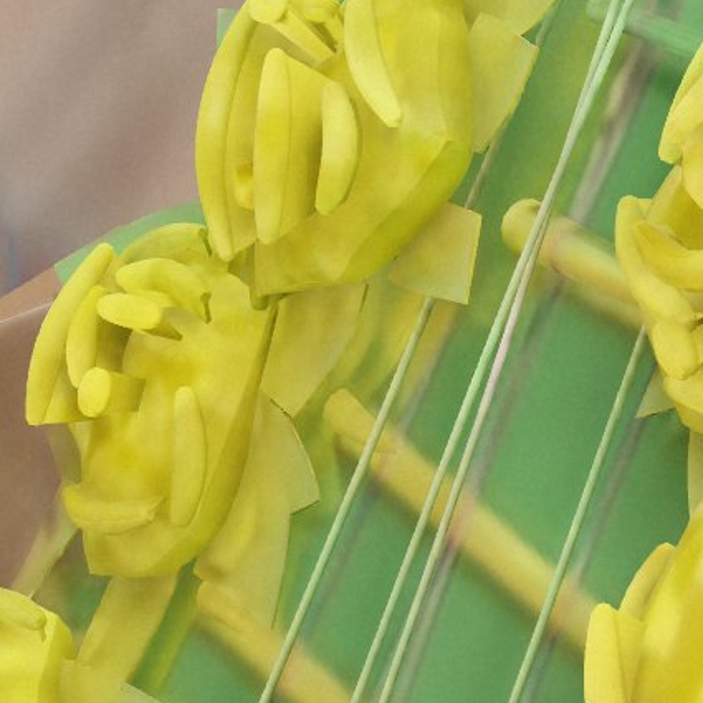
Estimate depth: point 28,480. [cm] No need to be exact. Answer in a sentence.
It's roughly 67 cm from the lens.
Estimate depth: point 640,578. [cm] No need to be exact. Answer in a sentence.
It's roughly 48 cm from the lens.
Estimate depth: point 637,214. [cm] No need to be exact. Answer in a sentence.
It's roughly 52 cm from the lens.
